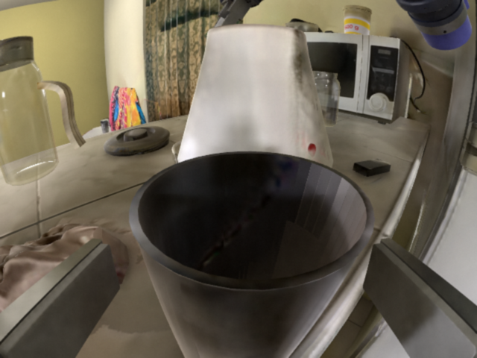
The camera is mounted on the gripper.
Prompt: In gripper coordinates, how is the clear blender jar located at (x=24, y=97) offset from the fingertips (cm)?
Response: left: 31.3 centimetres, up: 10.7 centimetres, forward: 20.6 centimetres

Prompt: In its own camera frame, must the tool tip rise or drop to point straight at the dark lid located at (x=124, y=143)?
Response: up

Prompt: Measure how far the small black block located at (x=361, y=168) is from the gripper's fingertips. Report lengths in cm.
Response: 30.8 centimetres

Prompt: Moving forward 10 centimetres along where it's aimed, does the hand stay short of the dark lid located at (x=124, y=143)? (yes/no)
Response: yes

